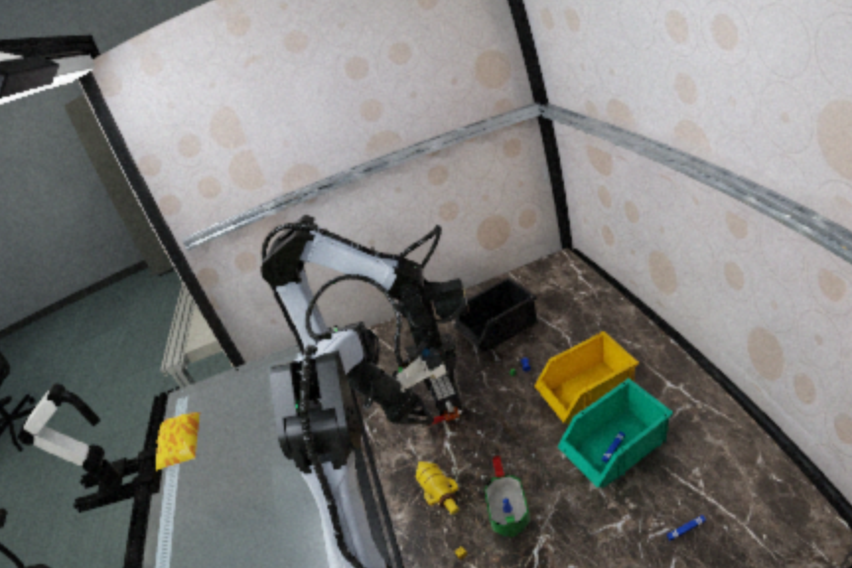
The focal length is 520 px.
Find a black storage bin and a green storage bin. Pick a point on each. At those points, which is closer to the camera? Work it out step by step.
Black storage bin: pixel (497, 300), depth ≈ 125.9 cm
Green storage bin: pixel (592, 444), depth ≈ 85.4 cm
Compare the depths: 85.4 < 125.9
Closer: green storage bin
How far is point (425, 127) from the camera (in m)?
1.244
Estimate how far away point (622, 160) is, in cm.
101.7
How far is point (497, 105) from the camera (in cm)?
124.6
